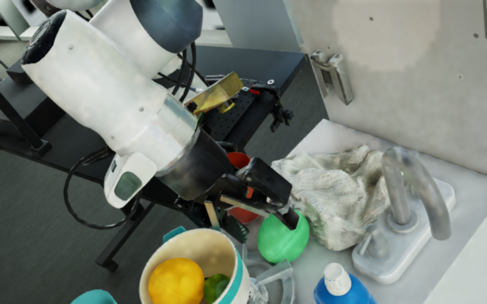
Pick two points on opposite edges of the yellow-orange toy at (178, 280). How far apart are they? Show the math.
Physical size ~ 6.4 cm
Edge pixels: (149, 280), (204, 280)
Size in the image = 204 - 149 = 55 px
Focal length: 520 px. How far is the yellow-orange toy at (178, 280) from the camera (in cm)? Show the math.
Distance from the camera = focal length * physical size / size in the image = 520 * 6.4 / 55 = 60.5 cm
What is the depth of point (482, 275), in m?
0.671
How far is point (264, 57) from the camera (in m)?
1.583
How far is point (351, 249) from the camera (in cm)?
64.6
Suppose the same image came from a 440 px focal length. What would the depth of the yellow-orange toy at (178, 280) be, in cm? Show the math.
Distance from the camera = focal length * physical size / size in the image = 440 * 6.4 / 55 = 51.2 cm
